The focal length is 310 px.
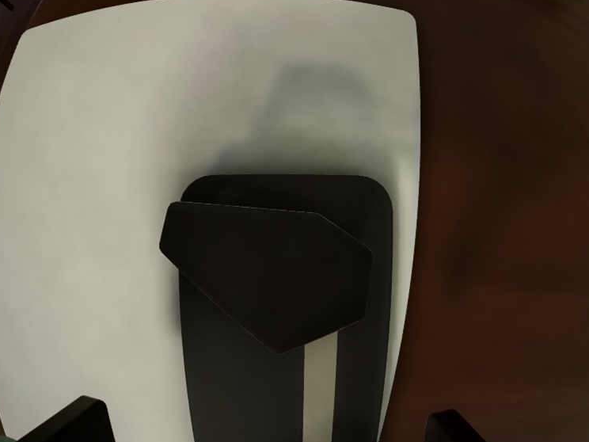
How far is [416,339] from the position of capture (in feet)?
0.341

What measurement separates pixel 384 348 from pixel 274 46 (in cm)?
10.7

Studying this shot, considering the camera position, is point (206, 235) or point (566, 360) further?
point (566, 360)

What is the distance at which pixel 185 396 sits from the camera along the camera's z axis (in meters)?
0.096

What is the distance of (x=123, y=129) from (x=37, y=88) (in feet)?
0.206

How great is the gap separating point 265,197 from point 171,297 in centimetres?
4.8

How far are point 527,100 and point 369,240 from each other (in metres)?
0.108

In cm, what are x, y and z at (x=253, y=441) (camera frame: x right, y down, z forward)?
(-1.3, 7.1, 8.1)

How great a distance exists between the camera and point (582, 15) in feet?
0.357

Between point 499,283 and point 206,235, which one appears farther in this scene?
point 499,283

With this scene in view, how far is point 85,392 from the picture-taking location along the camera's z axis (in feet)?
0.314

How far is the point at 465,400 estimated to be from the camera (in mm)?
103

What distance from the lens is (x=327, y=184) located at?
84mm

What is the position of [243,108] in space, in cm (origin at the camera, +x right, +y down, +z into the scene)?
(-1.7, -3.8, 9.9)

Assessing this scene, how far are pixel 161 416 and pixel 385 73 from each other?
0.501 ft

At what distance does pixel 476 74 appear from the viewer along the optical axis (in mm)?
107

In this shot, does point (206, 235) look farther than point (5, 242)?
No

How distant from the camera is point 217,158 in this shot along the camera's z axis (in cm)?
9.8

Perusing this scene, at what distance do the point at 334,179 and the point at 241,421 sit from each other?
79 millimetres

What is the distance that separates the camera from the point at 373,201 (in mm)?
84

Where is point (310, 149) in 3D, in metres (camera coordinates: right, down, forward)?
(0.005, -0.023, 0.098)
